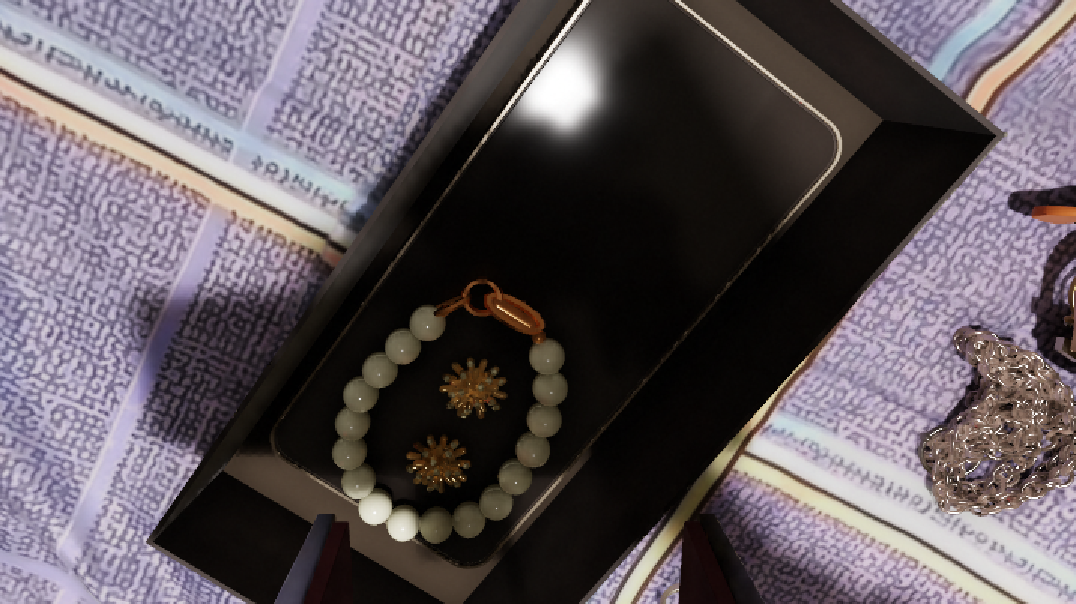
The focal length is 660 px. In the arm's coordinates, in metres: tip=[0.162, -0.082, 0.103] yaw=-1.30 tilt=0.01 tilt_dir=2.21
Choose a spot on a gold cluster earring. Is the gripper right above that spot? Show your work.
Gold cluster earring: pixel (441, 460)
Spot straight below the gripper: (513, 428)
Offset right in the image ≈ -0.020 m
Offset up in the image ≈ -0.008 m
Image right, in the arm's axes = (cos(yaw), sin(yaw)) = (cos(-1.30), sin(-1.30)) = (0.267, -0.964)
Image up, in the arm's axes = (-sin(yaw), cos(yaw)) = (0.964, 0.267)
Move = offset right · image right + offset up · image up = -0.020 · (0.267, -0.964) + (-0.008) · (0.964, 0.267) = (-0.013, 0.017) m
Target = tip + move = (0.162, -0.082) + (-0.013, 0.017) = (0.149, -0.065) m
Length of the move = √((-0.013)² + 0.017²) = 0.021 m
Lined up (within 0.02 m)? 0.021 ≥ 0.02, so no
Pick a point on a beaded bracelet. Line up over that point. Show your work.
Beaded bracelet: pixel (499, 501)
Spot straight below the gripper: (513, 428)
Offset right in the image ≈ -0.004 m
Offset up in the image ≈ -0.018 m
Image right, in the arm's axes = (cos(yaw), sin(yaw)) = (cos(-1.30), sin(-1.30)) = (0.267, -0.964)
Image up, in the arm's axes = (-sin(yaw), cos(yaw)) = (0.964, 0.267)
Move = offset right · image right + offset up · image up = -0.004 · (0.267, -0.964) + (-0.018) · (0.964, 0.267) = (-0.018, -0.001) m
Target = tip + move = (0.162, -0.082) + (-0.018, -0.001) = (0.144, -0.083) m
Length of the move = √((-0.018)² + (-0.001)²) = 0.018 m
Lined up before moving (within 0.02 m)? 0.018 < 0.02, so yes
